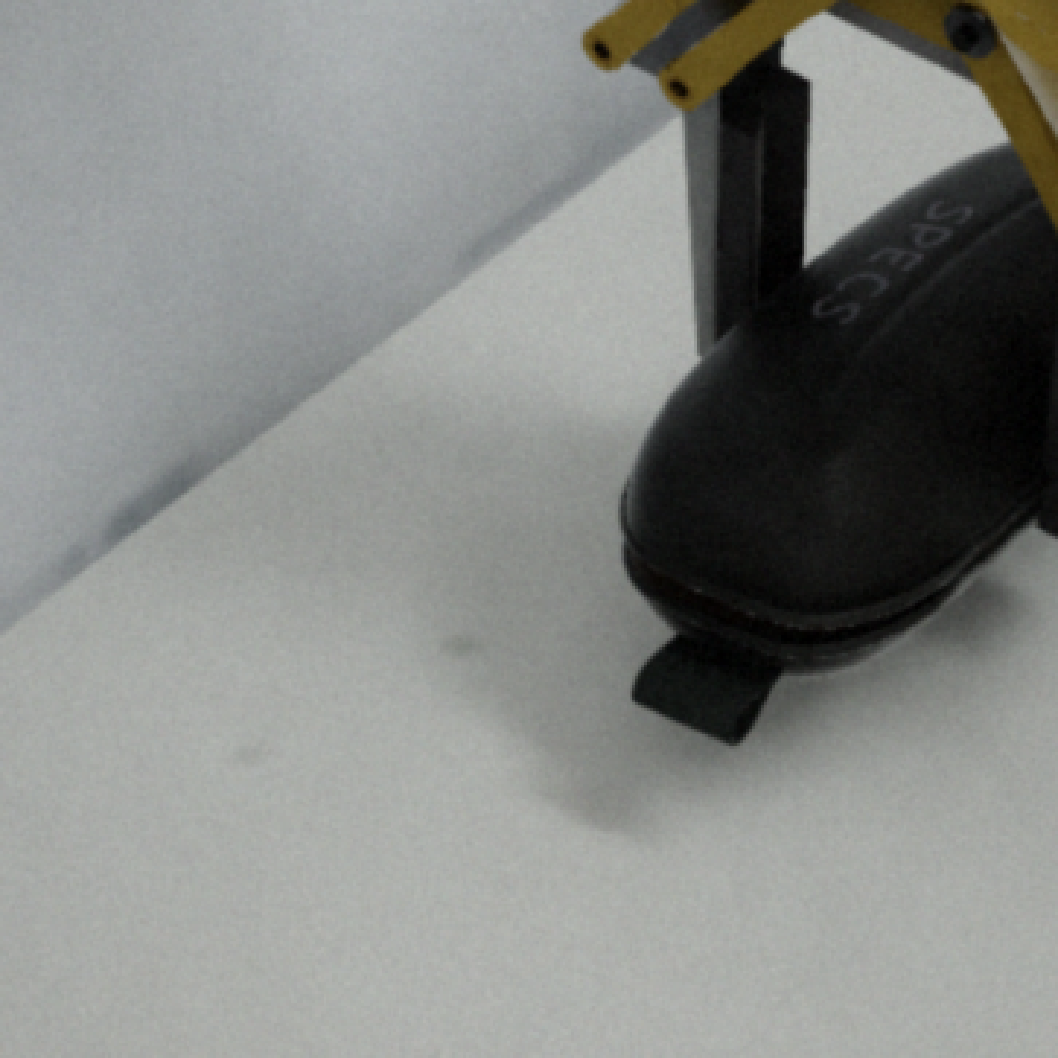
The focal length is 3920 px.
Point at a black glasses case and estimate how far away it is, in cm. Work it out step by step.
Location: (928, 345)
Edge pixels: (740, 321), (961, 591)
Size in the image = sqrt((961 - 740)^2 + (591 - 321)^2) = 349 px
Real size ≈ 7.1 cm
Depth = focal length * real size / size in the image = 3920 * 7.1 / 349 = 79.7 cm
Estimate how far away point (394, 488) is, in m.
0.840
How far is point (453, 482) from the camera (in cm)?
84.1
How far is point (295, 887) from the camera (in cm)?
74.2
